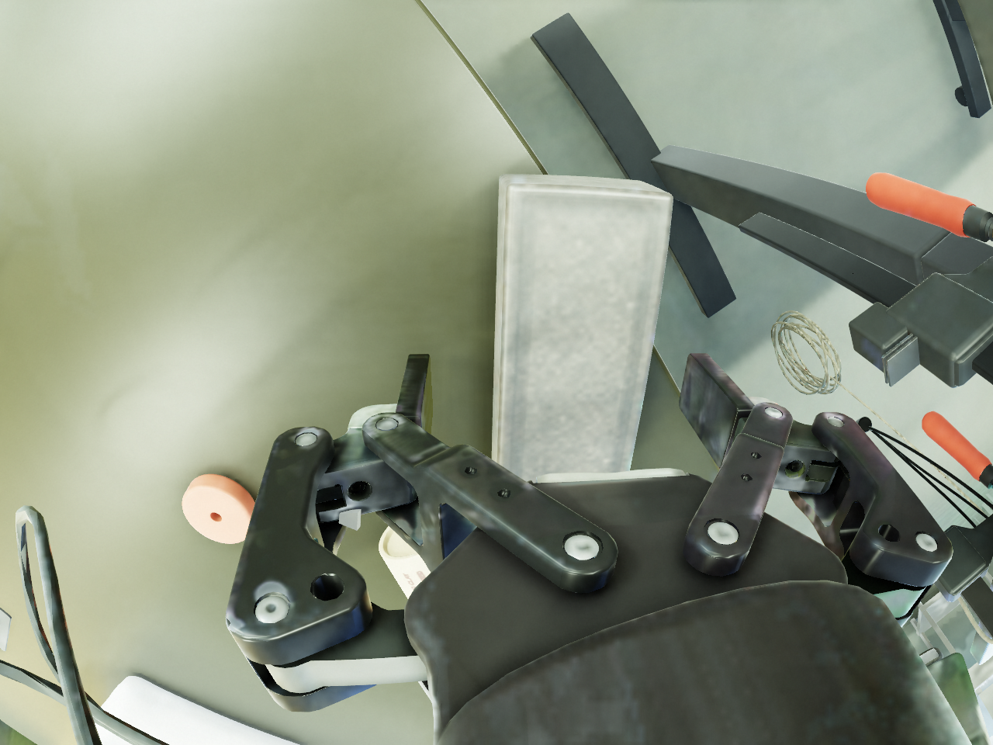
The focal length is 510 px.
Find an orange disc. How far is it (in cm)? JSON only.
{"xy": [228, 519], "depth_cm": 20.9}
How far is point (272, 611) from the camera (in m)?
0.068
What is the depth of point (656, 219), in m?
0.142
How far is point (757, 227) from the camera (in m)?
0.276
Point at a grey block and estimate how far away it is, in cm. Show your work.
Pixel: (588, 307)
Opposite edges: (495, 326), (655, 332)
Apparent size = √((655 − 495)² + (332 − 326)²) = 160 px
Real size ≈ 5.2 cm
Distance = focal length × real size / apparent size = 510 × 5.2 / 160 = 16.6 cm
